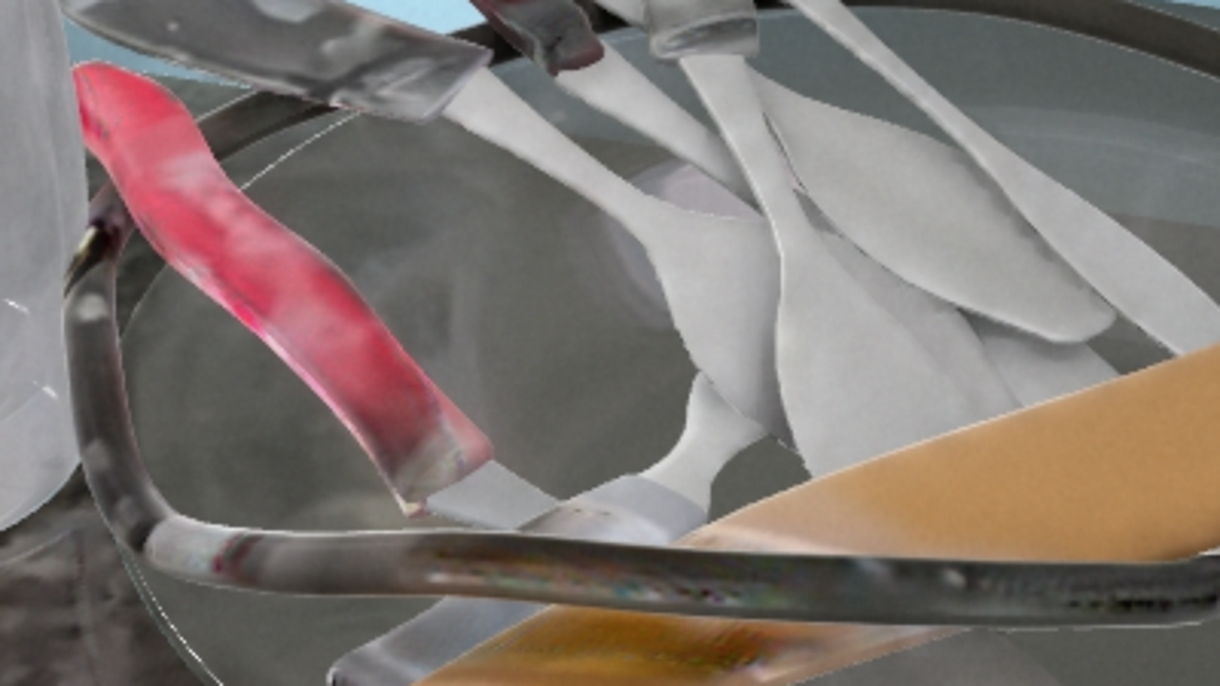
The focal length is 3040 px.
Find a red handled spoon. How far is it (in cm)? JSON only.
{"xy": [166, 190], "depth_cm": 41.9}
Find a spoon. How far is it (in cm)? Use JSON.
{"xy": [837, 385], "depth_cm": 41.9}
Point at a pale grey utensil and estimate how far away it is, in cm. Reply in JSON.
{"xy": [1148, 309], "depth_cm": 44.0}
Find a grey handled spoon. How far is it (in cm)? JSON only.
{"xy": [309, 56], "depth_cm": 46.1}
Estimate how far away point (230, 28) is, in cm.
46.6
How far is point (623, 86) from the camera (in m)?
0.462
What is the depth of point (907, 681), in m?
0.371
